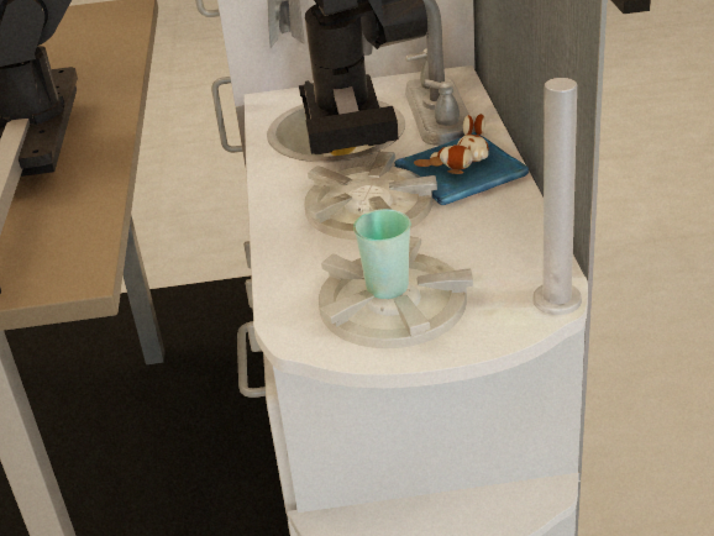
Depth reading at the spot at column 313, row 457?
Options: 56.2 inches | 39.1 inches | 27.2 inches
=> 39.1 inches
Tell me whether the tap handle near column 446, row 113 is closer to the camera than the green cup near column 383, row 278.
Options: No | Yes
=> No
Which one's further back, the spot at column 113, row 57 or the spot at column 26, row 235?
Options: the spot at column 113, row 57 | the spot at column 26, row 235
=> the spot at column 113, row 57
